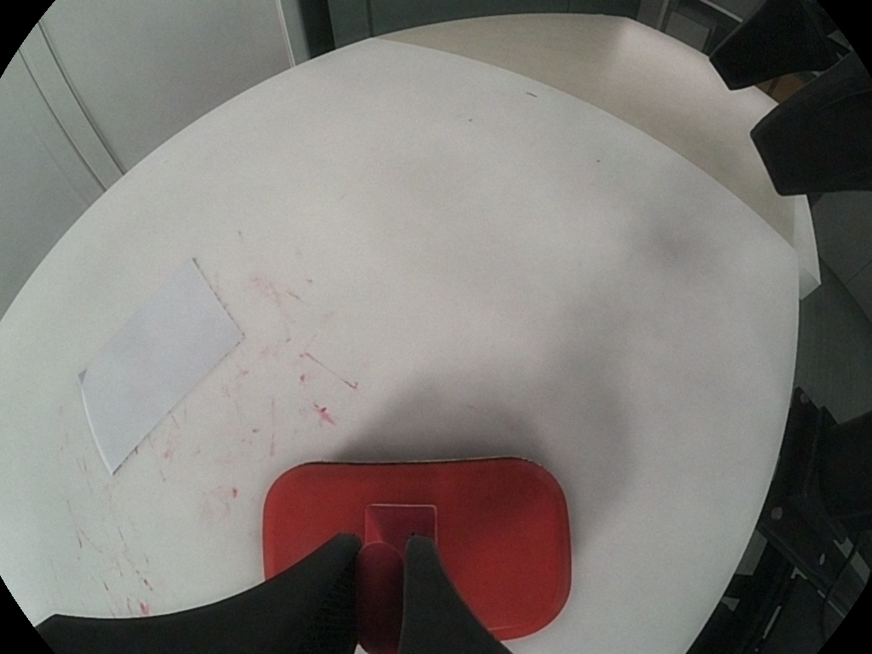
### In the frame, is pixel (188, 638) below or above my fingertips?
below

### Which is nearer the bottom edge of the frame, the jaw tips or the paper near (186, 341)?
the jaw tips

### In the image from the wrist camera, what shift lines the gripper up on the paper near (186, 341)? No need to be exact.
16cm to the left; 6cm up

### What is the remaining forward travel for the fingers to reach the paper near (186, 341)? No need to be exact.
approx. 12cm

